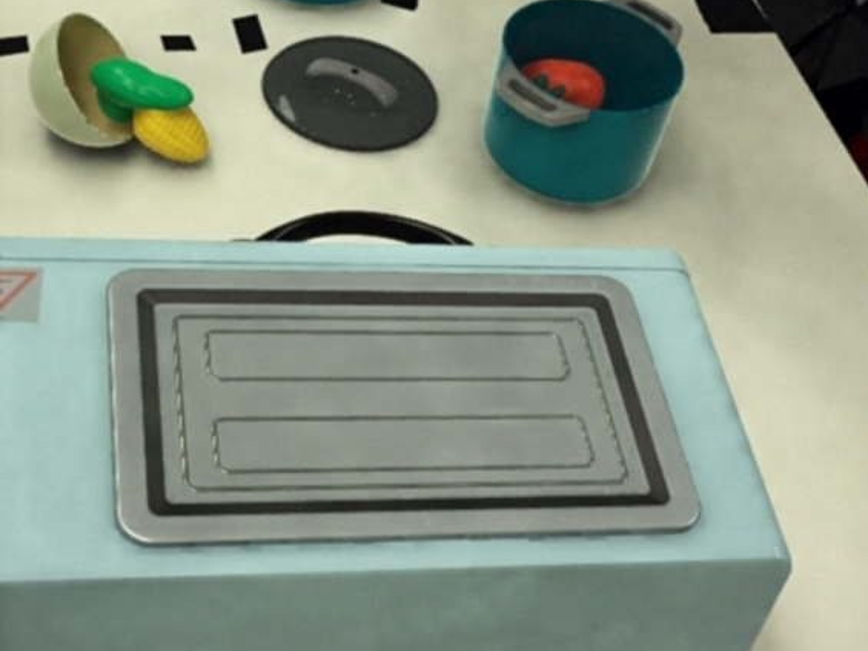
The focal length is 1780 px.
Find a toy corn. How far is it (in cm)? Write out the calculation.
Pixel: (152, 109)
Edges: (95, 64), (208, 146)
Apparent span = sqrt((208 - 95)^2 + (146 - 64)^2) = 140 px
True span: about 8.0 cm
Distance = focal length * true span / apparent span = 1780 * 8.0 / 140 = 101.7 cm
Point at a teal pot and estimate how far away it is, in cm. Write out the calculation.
Pixel: (540, 131)
Edges: (493, 75), (669, 115)
Apparent span = sqrt((669 - 493)^2 + (115 - 75)^2) = 180 px
True span: about 10.9 cm
Distance = focal length * true span / apparent span = 1780 * 10.9 / 180 = 107.8 cm
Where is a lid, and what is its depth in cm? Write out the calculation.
Pixel: (398, 111)
Edges: (261, 79), (437, 108)
Apparent span = sqrt((437 - 261)^2 + (108 - 79)^2) = 178 px
True span: about 11.2 cm
Distance = focal length * true span / apparent span = 1780 * 11.2 / 178 = 112.0 cm
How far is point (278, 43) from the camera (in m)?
1.15
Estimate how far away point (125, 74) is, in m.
1.02
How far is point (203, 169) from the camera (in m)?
1.05
